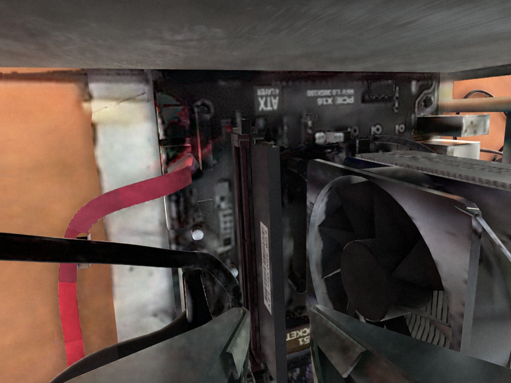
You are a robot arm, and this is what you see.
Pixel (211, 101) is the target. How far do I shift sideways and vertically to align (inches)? 1.3 inches to the left, 3.5 inches up
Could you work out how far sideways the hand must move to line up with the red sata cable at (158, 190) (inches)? 1.9 inches to the left
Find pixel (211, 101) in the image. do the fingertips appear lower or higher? lower
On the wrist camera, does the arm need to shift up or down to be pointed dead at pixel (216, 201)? up
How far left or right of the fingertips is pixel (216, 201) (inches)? 1.3 inches to the left
